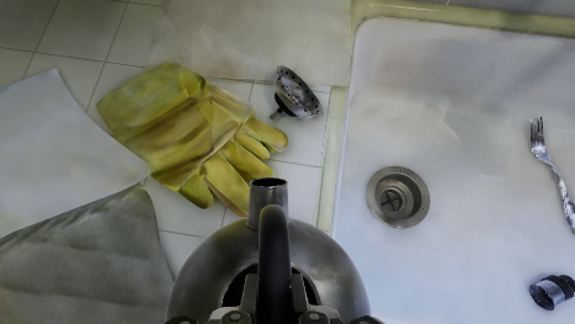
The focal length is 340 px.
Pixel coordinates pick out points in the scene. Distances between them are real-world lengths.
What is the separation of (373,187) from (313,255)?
1.225 feet

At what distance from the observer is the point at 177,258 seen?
16.02 inches

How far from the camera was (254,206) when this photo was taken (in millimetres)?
295

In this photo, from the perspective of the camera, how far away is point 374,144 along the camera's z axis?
64.9cm

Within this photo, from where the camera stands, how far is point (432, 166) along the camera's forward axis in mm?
638

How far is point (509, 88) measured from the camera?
619 millimetres

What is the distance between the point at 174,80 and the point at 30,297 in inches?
11.45

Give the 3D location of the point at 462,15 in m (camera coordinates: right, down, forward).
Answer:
(0.266, -0.223, 0.525)

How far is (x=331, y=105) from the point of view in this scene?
1.553 feet

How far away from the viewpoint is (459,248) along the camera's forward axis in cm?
59.6

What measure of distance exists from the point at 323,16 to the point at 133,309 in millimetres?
459

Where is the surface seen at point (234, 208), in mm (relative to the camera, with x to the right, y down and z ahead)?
(-65, 57, 421)

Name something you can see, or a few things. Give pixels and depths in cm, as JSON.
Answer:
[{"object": "yellow gloves", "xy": [171, 129], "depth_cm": 40.8}, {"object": "steel strainer", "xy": [291, 97], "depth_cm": 40.6}, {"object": "paper towel", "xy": [200, 40], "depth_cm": 49.2}]

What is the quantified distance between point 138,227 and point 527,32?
62.4 cm

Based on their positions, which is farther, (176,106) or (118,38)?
(118,38)

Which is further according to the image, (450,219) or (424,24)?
(450,219)

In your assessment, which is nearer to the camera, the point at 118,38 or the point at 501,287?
the point at 118,38

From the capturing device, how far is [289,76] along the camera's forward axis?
45.6 centimetres
